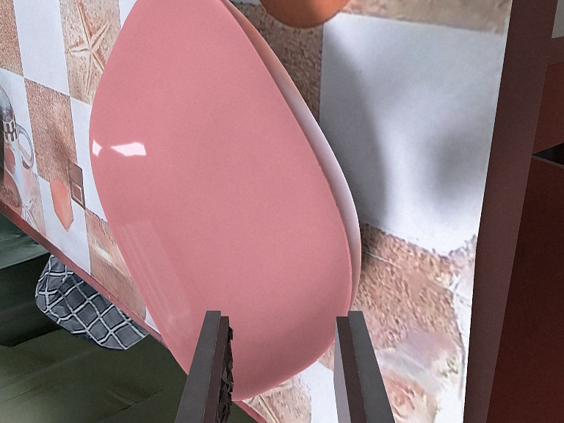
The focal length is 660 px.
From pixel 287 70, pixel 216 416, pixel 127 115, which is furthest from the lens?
pixel 127 115

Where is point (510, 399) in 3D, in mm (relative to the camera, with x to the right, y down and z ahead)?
(264, 217, 765)

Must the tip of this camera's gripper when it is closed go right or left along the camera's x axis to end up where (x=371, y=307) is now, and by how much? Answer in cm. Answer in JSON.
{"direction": "right", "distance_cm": 3.1}

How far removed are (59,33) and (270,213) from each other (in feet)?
0.627

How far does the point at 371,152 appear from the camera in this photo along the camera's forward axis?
0.694ft

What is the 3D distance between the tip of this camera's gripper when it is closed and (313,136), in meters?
0.063

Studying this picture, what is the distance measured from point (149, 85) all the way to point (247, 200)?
0.065 meters

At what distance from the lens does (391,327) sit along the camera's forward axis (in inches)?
8.86

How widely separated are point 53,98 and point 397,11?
0.267 metres

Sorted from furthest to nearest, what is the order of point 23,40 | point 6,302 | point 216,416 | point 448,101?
1. point 6,302
2. point 23,40
3. point 448,101
4. point 216,416

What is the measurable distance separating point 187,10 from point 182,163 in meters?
0.078

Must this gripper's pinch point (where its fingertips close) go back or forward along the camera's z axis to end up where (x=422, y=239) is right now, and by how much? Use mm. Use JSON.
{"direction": "forward", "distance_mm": 42}

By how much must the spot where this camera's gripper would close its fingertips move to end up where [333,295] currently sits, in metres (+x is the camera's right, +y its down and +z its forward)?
(0.017, -0.005, 0.066)

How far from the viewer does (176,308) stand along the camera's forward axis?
297 millimetres

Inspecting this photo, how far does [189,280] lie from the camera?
0.982 feet

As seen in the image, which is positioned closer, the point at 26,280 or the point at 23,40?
the point at 23,40

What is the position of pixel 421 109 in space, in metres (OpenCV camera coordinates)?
(0.041, -0.030, 0.192)

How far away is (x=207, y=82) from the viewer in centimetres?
26.4

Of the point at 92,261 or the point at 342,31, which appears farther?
the point at 92,261

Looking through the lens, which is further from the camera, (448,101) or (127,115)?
(127,115)

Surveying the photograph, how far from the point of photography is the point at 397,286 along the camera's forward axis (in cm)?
21.8

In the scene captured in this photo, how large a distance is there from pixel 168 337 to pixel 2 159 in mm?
280

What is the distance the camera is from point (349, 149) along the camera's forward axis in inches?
8.62

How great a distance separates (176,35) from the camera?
0.829 ft

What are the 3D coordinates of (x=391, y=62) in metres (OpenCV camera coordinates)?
(0.033, -0.044, 0.196)

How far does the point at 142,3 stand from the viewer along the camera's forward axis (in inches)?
9.43

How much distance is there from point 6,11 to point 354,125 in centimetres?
30.2
